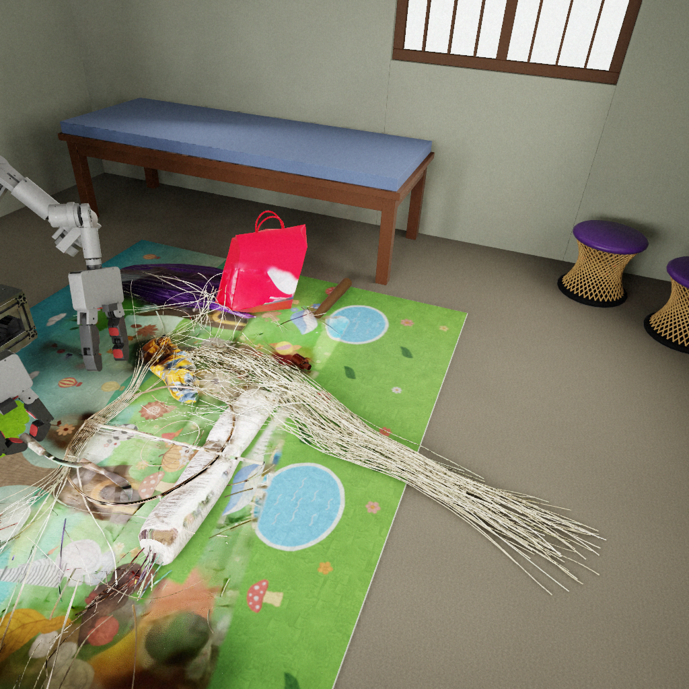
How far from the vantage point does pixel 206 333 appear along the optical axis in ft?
7.772

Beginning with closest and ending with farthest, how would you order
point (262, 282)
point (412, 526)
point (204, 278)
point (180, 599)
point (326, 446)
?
point (180, 599), point (412, 526), point (326, 446), point (262, 282), point (204, 278)

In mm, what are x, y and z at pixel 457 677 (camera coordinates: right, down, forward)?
(262, 776, 1299)

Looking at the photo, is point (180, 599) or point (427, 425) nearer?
point (180, 599)

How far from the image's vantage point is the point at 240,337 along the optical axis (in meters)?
2.337

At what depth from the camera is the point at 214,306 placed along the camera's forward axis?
2.484 m

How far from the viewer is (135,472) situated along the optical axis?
1.739 m

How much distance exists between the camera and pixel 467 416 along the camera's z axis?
2.037 metres

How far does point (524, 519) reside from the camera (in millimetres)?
1676

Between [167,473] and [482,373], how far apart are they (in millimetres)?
1250

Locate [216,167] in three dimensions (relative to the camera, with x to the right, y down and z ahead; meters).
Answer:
(-0.627, -0.872, 2.745)

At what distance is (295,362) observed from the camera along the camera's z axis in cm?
218.7

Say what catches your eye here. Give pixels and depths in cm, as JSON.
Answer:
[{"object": "brown wooden rod", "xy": [338, 295], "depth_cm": 261.4}, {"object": "long white roll", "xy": [188, 497], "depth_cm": 156.6}, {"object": "red bag", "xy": [274, 264], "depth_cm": 236.4}]

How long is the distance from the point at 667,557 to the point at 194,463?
1404mm

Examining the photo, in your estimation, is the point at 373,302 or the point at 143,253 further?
the point at 143,253

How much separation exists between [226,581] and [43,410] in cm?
70.5

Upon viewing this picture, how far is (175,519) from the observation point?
1495 mm

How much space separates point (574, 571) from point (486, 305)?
140.5 centimetres
